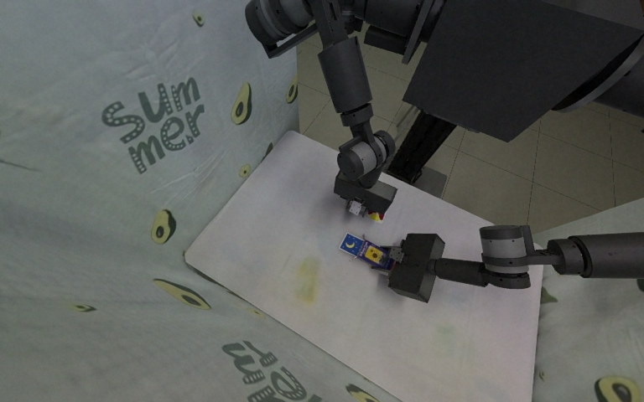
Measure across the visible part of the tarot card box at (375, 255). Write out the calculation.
Physical size ≈ 10.1 cm
Edges: (361, 247), (392, 265)
Size in the image = sqrt((392 - 361)^2 + (265 - 247)^2) = 36 px
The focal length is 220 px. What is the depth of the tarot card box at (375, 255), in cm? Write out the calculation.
Distance = focal length * physical size / size in the image = 220 * 10.1 / 36 = 61.7 cm
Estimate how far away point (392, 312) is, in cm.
60.1
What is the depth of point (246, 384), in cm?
20.0
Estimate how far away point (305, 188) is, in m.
0.75
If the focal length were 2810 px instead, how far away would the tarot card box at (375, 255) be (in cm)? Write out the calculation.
Distance = focal length * physical size / size in the image = 2810 * 10.1 / 36 = 788.4 cm
